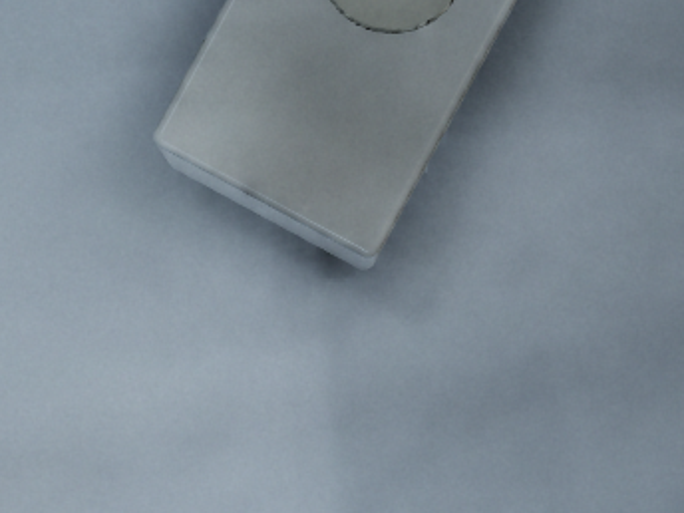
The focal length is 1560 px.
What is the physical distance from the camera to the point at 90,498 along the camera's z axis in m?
0.214

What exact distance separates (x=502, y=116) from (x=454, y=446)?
0.046m

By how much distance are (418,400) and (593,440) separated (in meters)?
0.025

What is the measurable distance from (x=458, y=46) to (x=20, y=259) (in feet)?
0.222

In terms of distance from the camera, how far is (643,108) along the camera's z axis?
0.220 metres

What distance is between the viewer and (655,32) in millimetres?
221

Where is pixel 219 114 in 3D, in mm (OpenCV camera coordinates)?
(-15, -18, 197)

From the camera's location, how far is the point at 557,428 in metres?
0.216

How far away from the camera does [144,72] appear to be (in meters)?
0.219

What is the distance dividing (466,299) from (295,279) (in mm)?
24

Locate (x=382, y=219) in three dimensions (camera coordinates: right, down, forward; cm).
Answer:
(0.5, -0.5, 19.7)

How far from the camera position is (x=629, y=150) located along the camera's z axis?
0.219m

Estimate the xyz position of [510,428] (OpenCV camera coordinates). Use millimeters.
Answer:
(23, 24, 216)

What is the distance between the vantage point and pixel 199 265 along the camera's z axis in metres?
0.217

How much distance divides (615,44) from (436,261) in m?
0.039

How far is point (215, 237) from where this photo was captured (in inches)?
8.57

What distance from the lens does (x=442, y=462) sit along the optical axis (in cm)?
21.5
